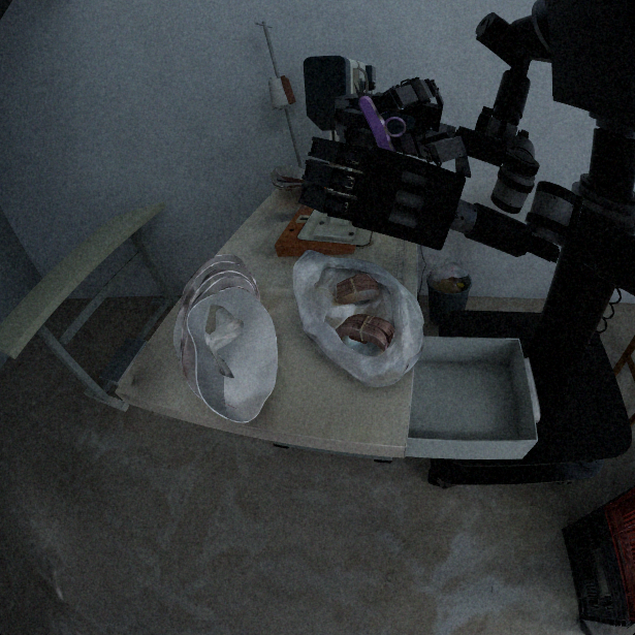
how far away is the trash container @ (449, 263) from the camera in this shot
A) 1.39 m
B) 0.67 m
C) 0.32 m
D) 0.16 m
A
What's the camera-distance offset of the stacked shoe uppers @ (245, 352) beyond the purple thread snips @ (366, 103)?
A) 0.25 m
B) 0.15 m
B
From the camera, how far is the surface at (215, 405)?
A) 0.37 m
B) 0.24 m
A
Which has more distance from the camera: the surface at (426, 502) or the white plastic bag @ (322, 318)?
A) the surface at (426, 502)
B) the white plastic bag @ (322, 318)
A
